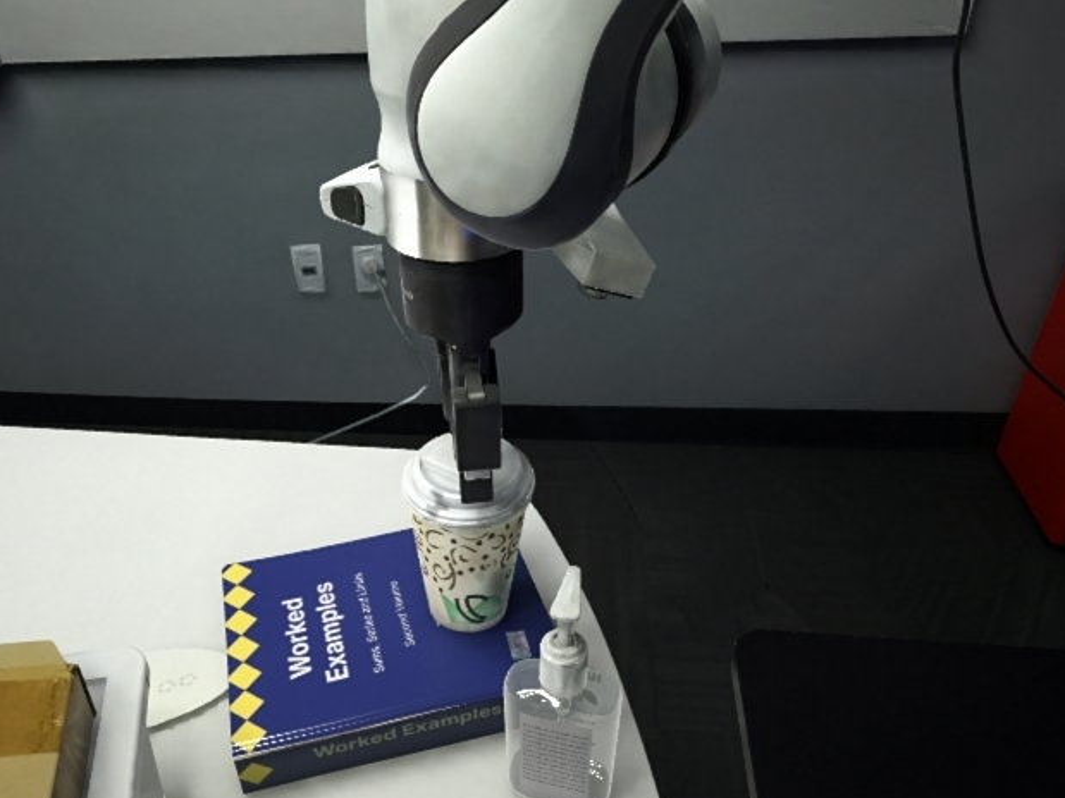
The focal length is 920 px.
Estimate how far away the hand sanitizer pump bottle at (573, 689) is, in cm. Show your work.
True size: about 7.1 cm
Opposite edges: (504, 689), (621, 689)
Size in the image = 621 - 504 = 117 px
Depth = focal length * true size / size in the image = 920 * 7.1 / 117 = 55.8 cm
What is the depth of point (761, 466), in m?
2.034
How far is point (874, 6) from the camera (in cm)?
154.8
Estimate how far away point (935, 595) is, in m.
1.695
